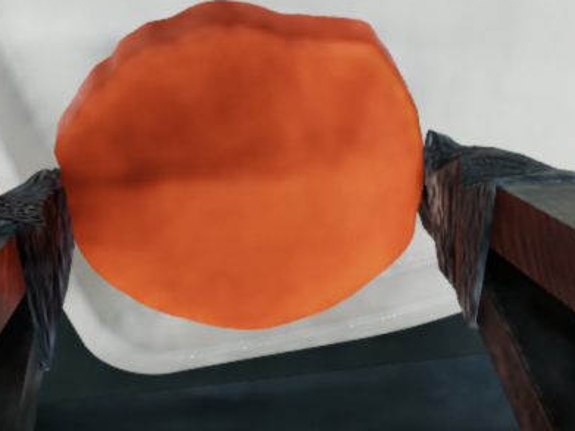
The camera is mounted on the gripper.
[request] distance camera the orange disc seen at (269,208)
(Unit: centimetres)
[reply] 14.5
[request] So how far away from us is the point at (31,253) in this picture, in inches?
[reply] 4.7
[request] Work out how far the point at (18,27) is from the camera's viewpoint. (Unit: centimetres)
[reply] 18.5
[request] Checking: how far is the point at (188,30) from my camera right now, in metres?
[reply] 0.127
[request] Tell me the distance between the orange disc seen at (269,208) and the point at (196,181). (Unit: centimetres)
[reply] 1.2
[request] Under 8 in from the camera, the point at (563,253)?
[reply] Yes.
